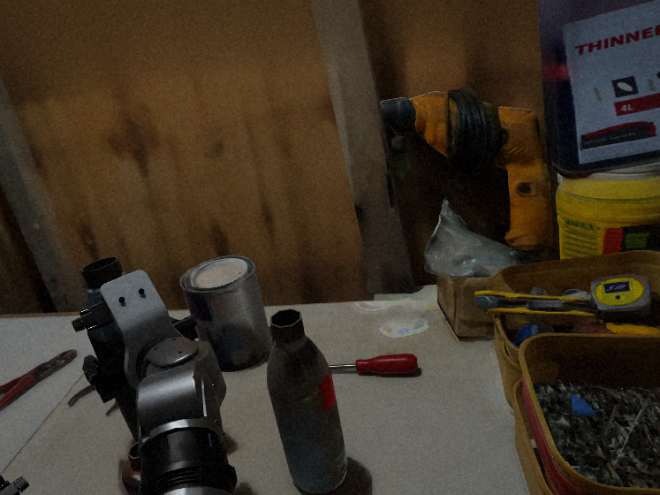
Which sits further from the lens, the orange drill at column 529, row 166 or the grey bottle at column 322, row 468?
the orange drill

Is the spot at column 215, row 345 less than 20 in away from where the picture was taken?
nope

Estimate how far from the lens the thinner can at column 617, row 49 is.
approximately 23.3 in

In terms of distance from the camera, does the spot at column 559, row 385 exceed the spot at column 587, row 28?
nope

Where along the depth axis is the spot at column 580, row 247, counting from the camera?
approximately 26.6 in

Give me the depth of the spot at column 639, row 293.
approximately 22.9 in

